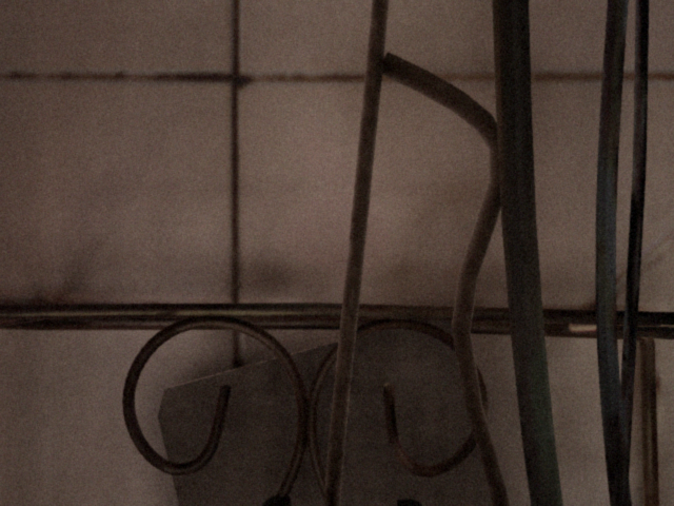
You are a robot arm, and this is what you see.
Euclidean distance to the wire wall rack at [299, 318] from fingertips: 4.6 inches
Euclidean distance to point [246, 378] from fingertips: 4.0 inches
Euclidean distance to the dark power cord at [607, 209] from fingertips: 2.9 inches
Euclidean distance to point [183, 400] from fingertips: 4.2 inches
